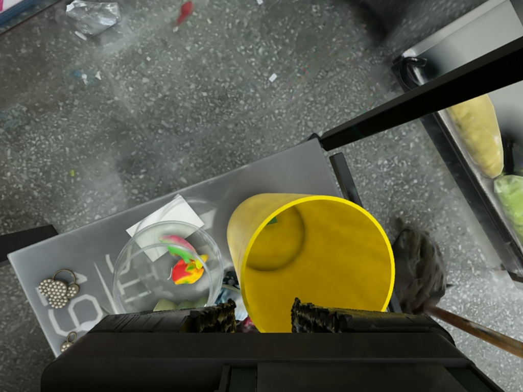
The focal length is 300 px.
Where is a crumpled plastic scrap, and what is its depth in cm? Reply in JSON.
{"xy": [88, 21], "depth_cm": 57.9}
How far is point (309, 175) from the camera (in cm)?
31.2
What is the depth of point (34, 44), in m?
0.611
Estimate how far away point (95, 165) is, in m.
0.636
